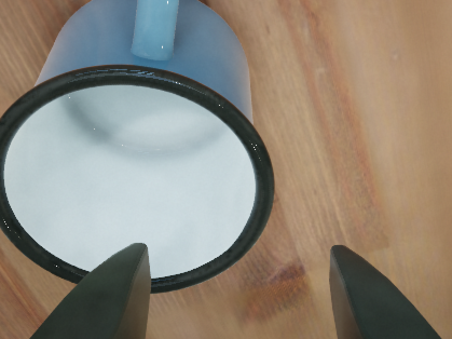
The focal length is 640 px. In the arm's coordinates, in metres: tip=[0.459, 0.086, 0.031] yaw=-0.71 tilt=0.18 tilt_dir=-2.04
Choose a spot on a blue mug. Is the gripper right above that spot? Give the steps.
Blue mug: at (165, 108)
Going straight down, the gripper lands at: (235, 53)
Gap right in the image ≈ -0.030 m
Gap up in the image ≈ -0.026 m
Image right, in the arm's axes = (cos(yaw), sin(yaw)) = (cos(-0.71), sin(-0.71)) = (0.758, -0.652)
Image up, in the arm's axes = (-sin(yaw), cos(yaw)) = (0.652, 0.758)
Move = gap right × image right + gap up × image up = -0.030 × (0.758, -0.652) + (-0.026) × (0.652, 0.758) = (-0.040, 0.000) m
New position = tip + move = (0.459, 0.086) + (-0.040, 0.000) = (0.419, 0.086) m
Length of the move = √((-0.040)² + 0.000²) = 0.040 m
Lined up (within 0.02 m)? 0.040 ≥ 0.02, so no
